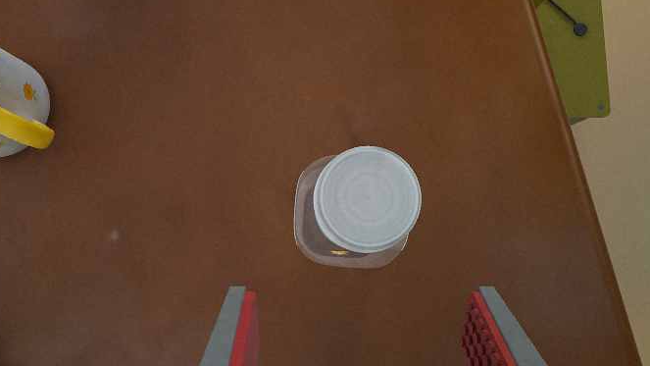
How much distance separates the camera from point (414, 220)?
153mm

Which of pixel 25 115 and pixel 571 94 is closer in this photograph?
pixel 25 115

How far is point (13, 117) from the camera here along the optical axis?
29.3 centimetres

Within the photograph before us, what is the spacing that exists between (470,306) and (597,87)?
3.109ft

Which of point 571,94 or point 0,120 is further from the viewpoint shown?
point 571,94

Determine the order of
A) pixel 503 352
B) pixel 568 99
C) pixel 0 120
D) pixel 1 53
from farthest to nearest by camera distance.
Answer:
1. pixel 568 99
2. pixel 1 53
3. pixel 0 120
4. pixel 503 352

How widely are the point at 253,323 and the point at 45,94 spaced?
34.7cm

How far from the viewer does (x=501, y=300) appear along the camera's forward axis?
11.9cm

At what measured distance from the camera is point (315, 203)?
0.162 meters

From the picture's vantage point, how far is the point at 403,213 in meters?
0.153

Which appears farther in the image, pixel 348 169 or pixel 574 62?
pixel 574 62

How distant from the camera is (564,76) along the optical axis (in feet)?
2.897

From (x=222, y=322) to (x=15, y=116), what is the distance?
0.918ft

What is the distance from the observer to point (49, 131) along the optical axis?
1.046 feet

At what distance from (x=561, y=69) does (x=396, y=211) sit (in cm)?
90.0

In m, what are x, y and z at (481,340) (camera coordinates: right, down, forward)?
(0.043, 0.044, 0.117)

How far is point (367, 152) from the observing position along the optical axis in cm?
15.6

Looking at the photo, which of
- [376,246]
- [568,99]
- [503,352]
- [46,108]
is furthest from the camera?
[568,99]

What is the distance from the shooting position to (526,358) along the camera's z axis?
4.01 inches

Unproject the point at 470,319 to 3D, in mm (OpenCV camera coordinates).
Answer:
(43, 40, 124)

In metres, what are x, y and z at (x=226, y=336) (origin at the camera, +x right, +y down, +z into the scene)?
(-0.025, 0.039, 0.106)

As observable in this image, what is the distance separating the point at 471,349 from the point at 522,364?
2.3 cm
